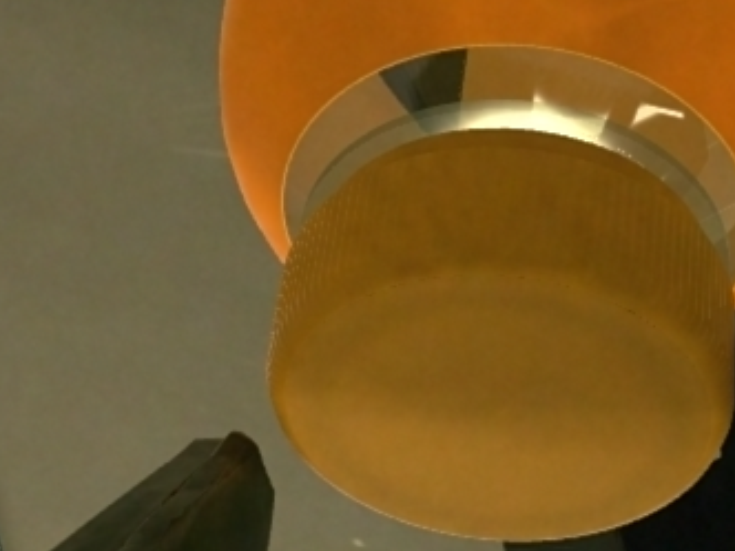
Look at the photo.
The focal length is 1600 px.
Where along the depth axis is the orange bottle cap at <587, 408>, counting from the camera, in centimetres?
13.1 cm.

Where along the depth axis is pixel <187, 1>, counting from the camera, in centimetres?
30.7 cm.

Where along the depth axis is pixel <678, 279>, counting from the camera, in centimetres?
12.4 cm.

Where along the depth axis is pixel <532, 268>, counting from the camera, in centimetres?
12.0 cm.

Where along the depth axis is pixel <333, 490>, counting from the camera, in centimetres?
44.4 cm.

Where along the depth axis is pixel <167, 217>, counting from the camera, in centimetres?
36.3 cm.

